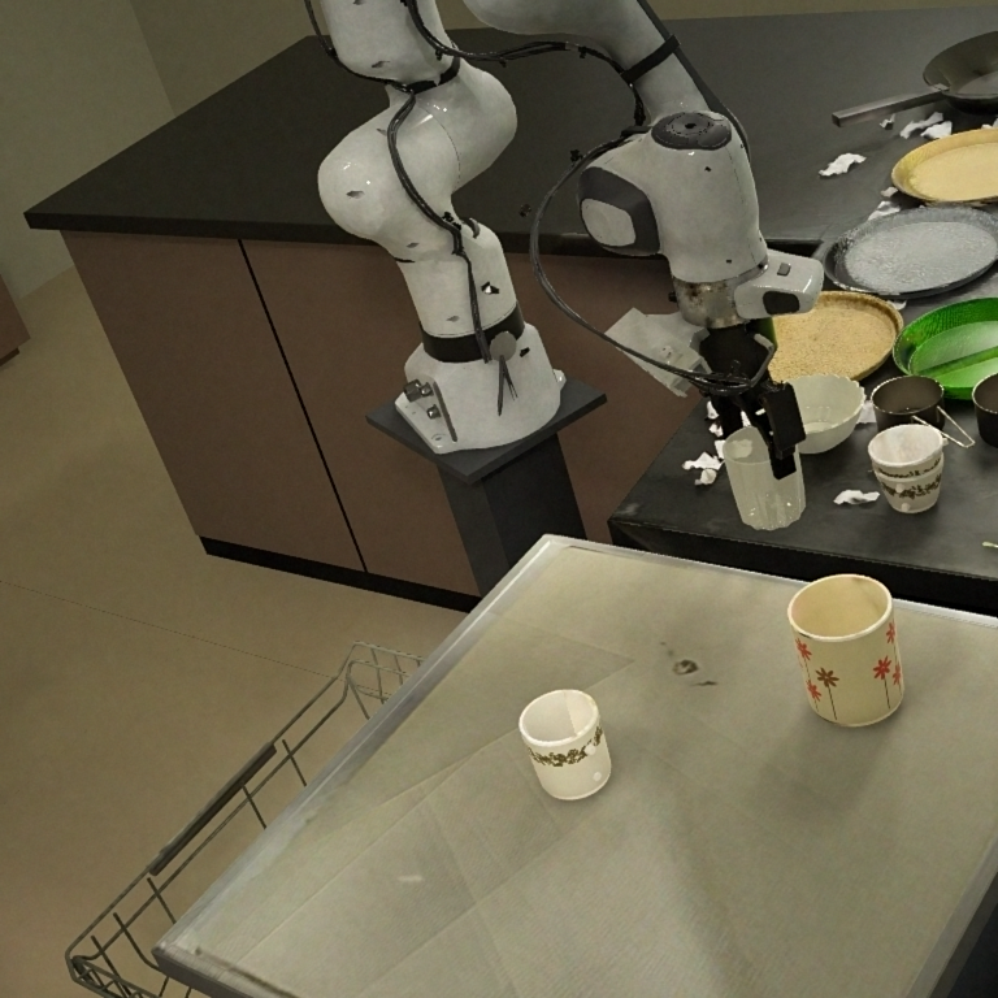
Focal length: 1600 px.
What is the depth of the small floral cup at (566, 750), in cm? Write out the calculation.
Actual size ~ 9.0 cm
Endpoints: (552, 692), (578, 799)
Apparent size = sqrt((578 - 552)**2 + (799 - 692)**2) = 110 px
Depth = focal length * actual size / apparent size = 1600 * 9.0 / 110 = 130.9 cm
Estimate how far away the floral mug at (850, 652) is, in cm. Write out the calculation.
Actual size ~ 12.5 cm
Endpoints: (831, 575), (868, 724)
Apparent size = sqrt((868 - 831)**2 + (724 - 575)**2) = 154 px
Depth = focal length * actual size / apparent size = 1600 * 12.5 / 154 = 129.9 cm
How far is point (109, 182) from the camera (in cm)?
302.5
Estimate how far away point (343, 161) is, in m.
1.607
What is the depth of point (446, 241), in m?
1.683
